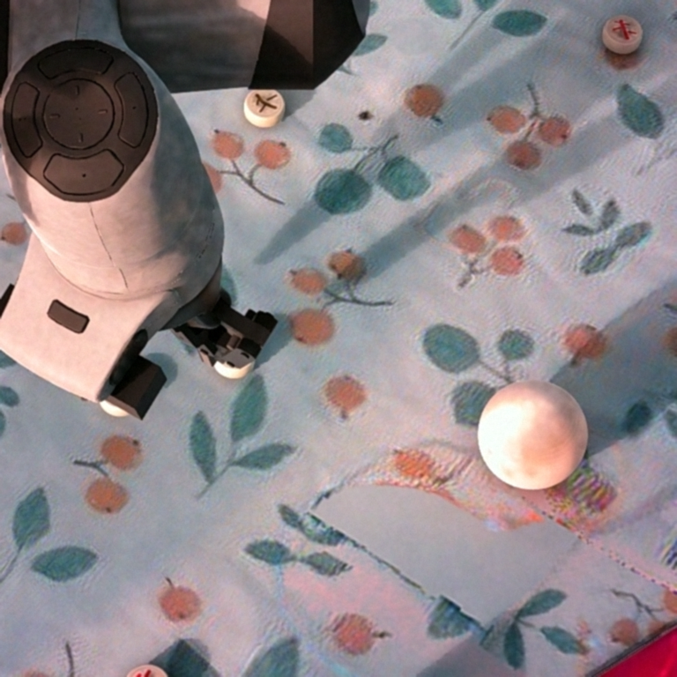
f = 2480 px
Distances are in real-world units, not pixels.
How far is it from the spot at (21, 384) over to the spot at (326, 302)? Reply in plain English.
The direct distance between the spot at (21, 384) and the spot at (326, 302) works out to 0.19 m.
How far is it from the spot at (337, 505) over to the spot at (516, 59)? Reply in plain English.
The direct distance between the spot at (337, 505) and the spot at (516, 59) works out to 0.34 m.
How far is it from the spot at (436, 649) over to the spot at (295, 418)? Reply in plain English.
The direct distance between the spot at (436, 649) and the spot at (295, 418) works out to 0.16 m.
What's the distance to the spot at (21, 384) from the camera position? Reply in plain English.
The spot at (21, 384) has a depth from the camera of 1.43 m.
